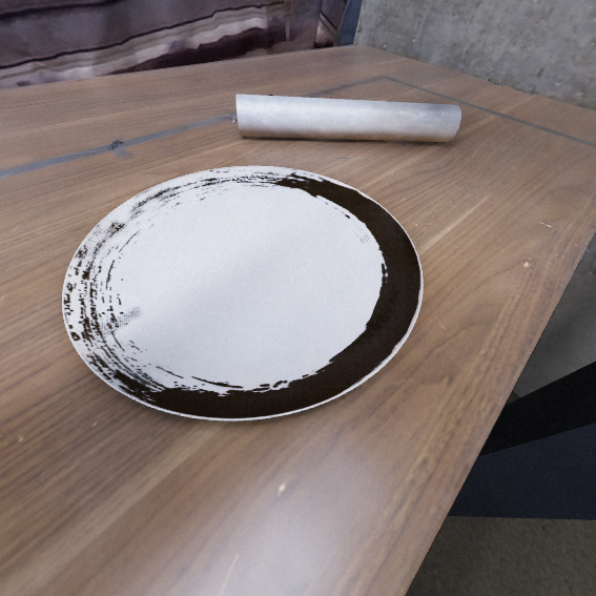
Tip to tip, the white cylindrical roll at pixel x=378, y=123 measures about 30.3 centimeters.
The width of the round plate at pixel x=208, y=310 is 24.9 centimeters.
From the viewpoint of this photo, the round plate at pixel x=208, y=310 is 19.3 centimeters away.
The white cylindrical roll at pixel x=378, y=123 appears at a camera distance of 36.6 centimeters.
